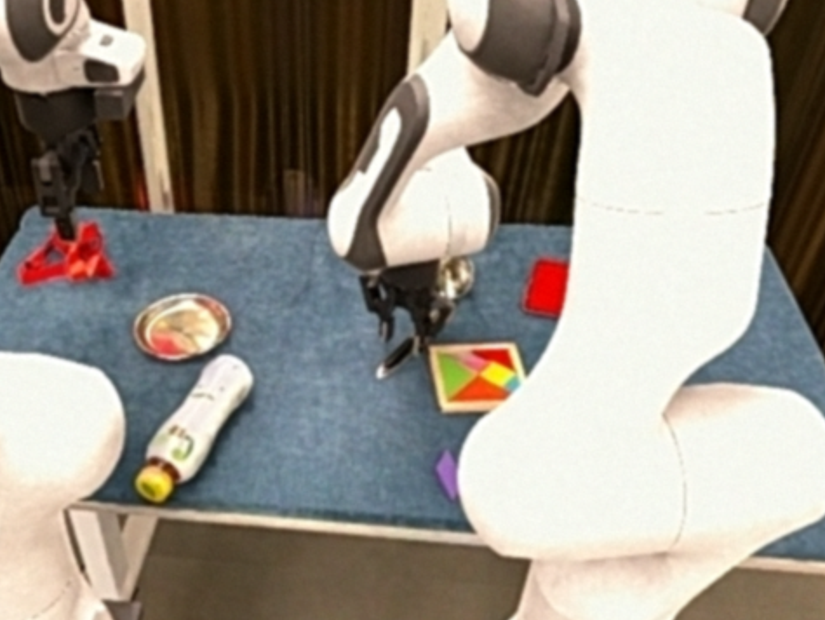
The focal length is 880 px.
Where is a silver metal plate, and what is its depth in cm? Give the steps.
Pixel: (185, 335)
Edges: (134, 326), (229, 326)
Size in the image = 229 - 134 = 95 px
Actual size: about 13.5 cm
Distance from the camera = focal length * actual size / size in the image = 880 * 13.5 / 95 = 125.1 cm
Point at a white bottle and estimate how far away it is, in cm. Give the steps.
Pixel: (221, 394)
Edges: (181, 405), (217, 430)
Size in the image = sqrt((217 - 181)^2 + (430 - 405)^2) = 44 px
Actual size: about 5.2 cm
Distance from the camera = focal length * actual size / size in the image = 880 * 5.2 / 44 = 104.0 cm
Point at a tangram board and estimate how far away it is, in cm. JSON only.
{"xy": [460, 354], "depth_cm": 120.3}
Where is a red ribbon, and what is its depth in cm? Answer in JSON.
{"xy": [94, 258], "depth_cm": 134.8}
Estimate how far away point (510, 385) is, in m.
1.147
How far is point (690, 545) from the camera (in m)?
0.583
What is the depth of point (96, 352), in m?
1.224
